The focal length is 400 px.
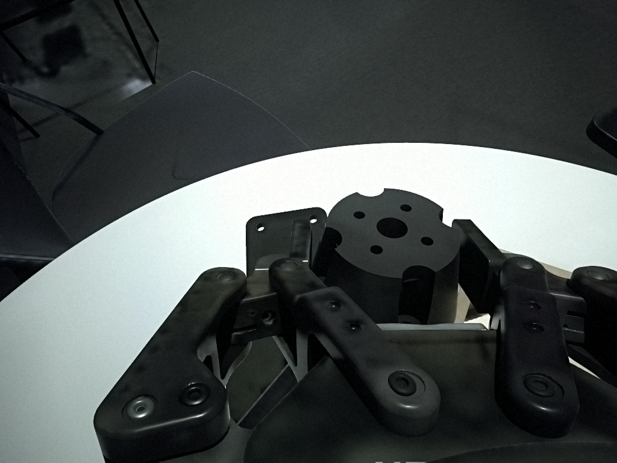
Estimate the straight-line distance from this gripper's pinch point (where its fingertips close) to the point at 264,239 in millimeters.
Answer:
114

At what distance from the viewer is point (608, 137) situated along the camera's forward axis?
54.0 cm

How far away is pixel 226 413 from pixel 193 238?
0.32 meters

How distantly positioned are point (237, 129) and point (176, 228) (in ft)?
1.59

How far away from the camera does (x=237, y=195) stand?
0.40 metres

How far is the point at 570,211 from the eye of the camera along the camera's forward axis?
34.5cm

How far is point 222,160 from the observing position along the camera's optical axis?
2.605 ft

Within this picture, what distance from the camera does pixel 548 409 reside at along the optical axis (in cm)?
6.9

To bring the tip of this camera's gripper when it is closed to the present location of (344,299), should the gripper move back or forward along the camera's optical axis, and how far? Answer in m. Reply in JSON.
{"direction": "back", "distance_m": 0.074}

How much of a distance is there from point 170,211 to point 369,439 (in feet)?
1.22

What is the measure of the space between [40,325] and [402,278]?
365 millimetres

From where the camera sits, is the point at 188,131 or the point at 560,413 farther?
the point at 188,131

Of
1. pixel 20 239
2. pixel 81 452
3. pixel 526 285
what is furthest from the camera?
pixel 20 239

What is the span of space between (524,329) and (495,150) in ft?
1.12

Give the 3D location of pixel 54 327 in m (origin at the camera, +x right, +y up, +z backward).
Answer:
(-0.228, -0.086, -0.360)

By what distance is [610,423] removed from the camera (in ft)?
0.24

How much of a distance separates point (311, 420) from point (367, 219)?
0.09 m

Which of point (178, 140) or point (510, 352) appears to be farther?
point (178, 140)

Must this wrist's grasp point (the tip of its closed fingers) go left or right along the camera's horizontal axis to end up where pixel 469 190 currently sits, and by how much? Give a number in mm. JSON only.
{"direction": "right", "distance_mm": 118}

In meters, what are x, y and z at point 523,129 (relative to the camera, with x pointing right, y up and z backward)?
(0.914, 0.433, -1.703)

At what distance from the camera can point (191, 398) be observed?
0.248ft

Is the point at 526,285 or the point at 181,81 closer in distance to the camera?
the point at 526,285

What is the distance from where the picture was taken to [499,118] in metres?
1.75

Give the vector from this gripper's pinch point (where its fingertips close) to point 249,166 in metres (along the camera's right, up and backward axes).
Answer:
(-0.092, 0.069, -0.246)

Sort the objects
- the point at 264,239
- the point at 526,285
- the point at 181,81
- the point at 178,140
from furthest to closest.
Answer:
the point at 181,81 → the point at 178,140 → the point at 264,239 → the point at 526,285

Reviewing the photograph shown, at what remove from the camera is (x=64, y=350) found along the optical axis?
34.8 cm

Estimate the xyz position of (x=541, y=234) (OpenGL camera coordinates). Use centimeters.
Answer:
(19.7, -0.3, -33.9)
